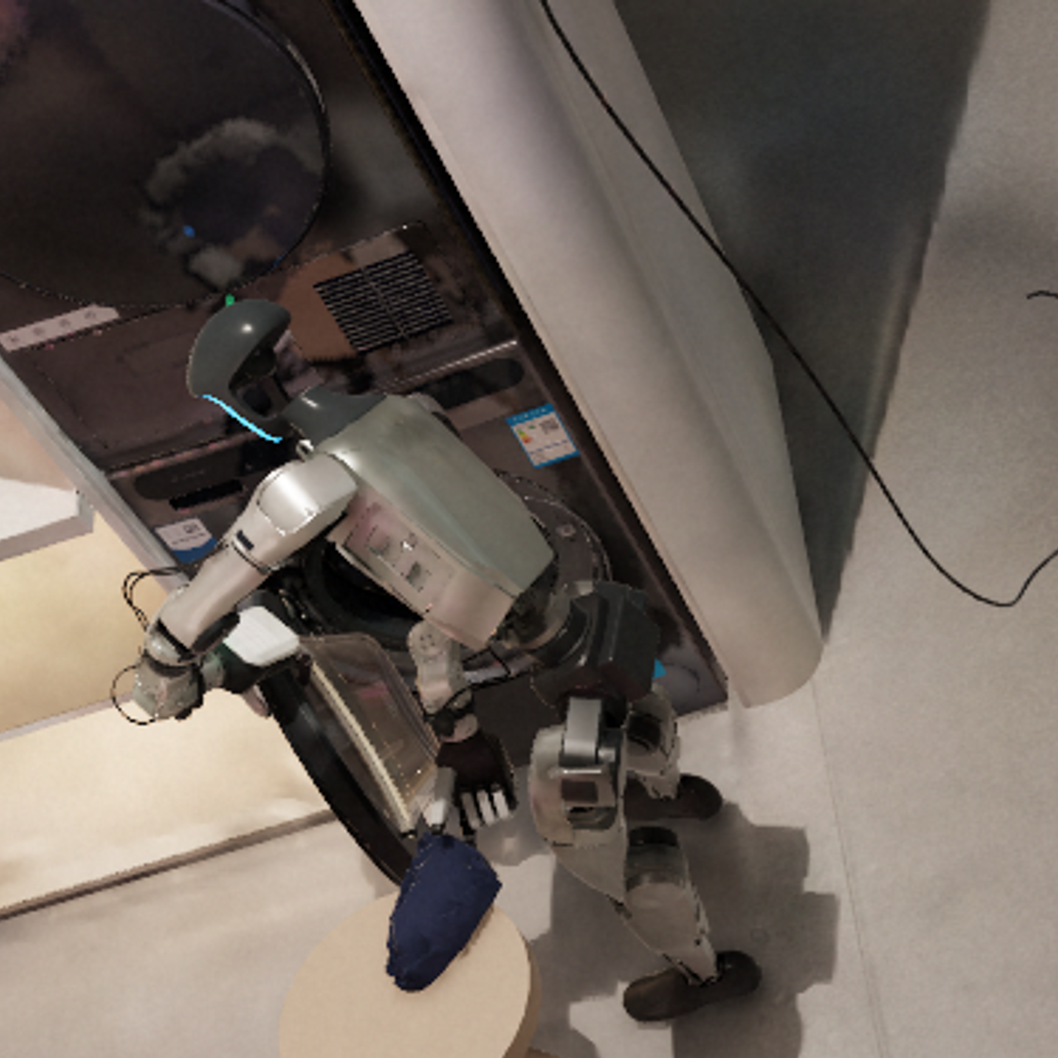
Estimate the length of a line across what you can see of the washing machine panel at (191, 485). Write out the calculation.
Real span ≈ 20.3 cm
Edge pixels: (128, 504), (267, 463)
Apparent span = √((267 - 128)² + (504 - 463)²) = 145 px
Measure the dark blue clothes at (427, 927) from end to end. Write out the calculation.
Real span ≈ 20.2 cm
Edge pixels: (398, 987), (468, 846)
Apparent span = √((468 - 398)² + (987 - 846)²) = 157 px
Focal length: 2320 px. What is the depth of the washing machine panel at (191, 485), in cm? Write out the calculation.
Depth = focal length · real span / apparent span = 2320 · 20.3 / 145 = 324.8 cm
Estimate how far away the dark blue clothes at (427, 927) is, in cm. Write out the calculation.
Depth = focal length · real span / apparent span = 2320 · 20.2 / 157 = 298.5 cm
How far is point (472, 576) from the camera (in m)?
2.64
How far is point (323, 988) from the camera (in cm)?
294.7
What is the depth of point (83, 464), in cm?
298.8
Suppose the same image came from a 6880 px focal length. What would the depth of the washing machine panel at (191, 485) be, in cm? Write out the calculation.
Depth = focal length · real span / apparent span = 6880 · 20.3 / 145 = 963.2 cm
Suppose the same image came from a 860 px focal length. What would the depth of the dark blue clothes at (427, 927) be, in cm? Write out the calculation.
Depth = focal length · real span / apparent span = 860 · 20.2 / 157 = 110.6 cm
